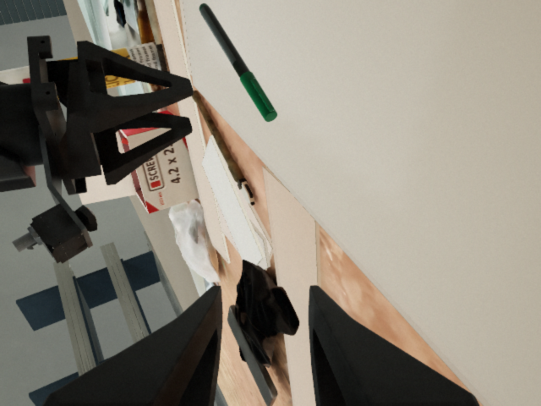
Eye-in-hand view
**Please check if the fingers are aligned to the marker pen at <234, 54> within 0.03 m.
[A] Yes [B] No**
[B] No

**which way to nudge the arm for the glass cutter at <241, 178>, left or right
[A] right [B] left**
[B] left

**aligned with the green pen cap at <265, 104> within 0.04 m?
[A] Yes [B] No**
[A] Yes

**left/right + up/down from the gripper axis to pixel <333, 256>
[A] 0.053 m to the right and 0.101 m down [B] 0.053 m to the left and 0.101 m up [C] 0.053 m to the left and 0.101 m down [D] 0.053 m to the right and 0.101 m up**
[A] 0.053 m to the right and 0.101 m down

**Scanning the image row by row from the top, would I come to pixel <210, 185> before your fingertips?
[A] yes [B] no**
[A] yes

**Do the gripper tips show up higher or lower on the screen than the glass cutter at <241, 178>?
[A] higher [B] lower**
[B] lower

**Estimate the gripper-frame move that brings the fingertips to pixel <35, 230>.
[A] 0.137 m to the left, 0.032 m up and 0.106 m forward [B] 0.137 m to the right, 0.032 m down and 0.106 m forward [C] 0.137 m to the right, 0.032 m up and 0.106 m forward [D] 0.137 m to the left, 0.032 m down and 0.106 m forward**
[D] 0.137 m to the left, 0.032 m down and 0.106 m forward

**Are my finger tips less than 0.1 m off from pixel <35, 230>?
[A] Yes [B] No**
[B] No

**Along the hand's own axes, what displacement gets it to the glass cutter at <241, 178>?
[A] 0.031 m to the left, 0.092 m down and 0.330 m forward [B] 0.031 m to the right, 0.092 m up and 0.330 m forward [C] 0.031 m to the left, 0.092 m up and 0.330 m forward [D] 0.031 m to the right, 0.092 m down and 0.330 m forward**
[A] 0.031 m to the left, 0.092 m down and 0.330 m forward

